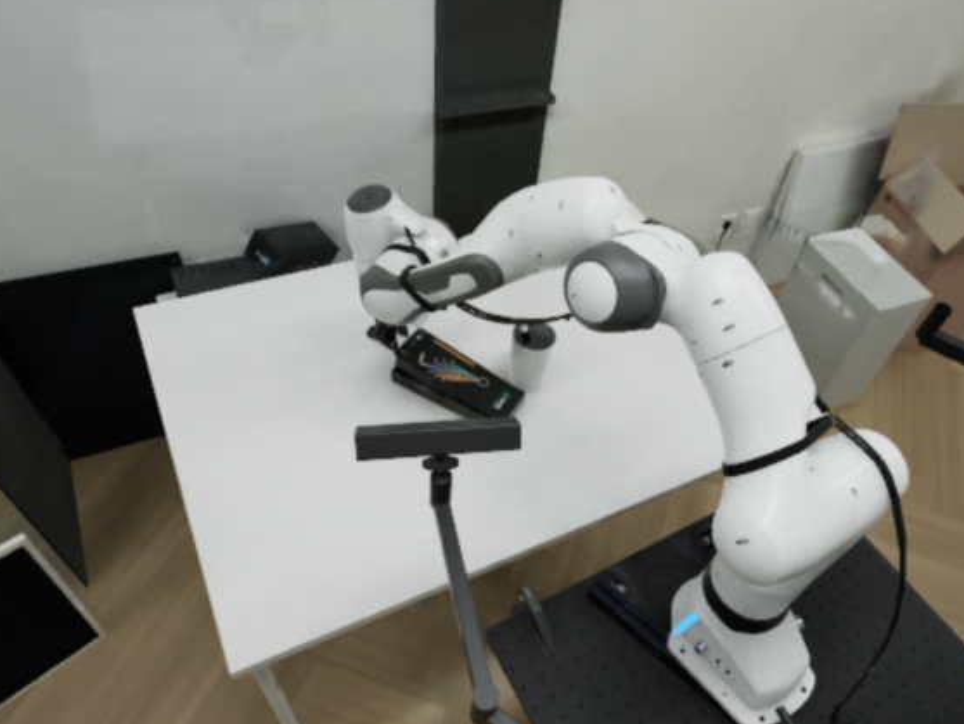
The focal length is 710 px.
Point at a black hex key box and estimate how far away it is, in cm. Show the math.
Pixel: (480, 385)
Edge pixels: (441, 406), (470, 358)
Span in pixels = sqrt((470 - 441)^2 + (406 - 358)^2) = 56 px
True span ≈ 10.8 cm
Distance = focal length * true span / span in pixels = 710 * 10.8 / 56 = 136.9 cm
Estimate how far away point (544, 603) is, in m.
1.082
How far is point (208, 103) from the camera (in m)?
1.480
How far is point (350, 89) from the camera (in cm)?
159.4
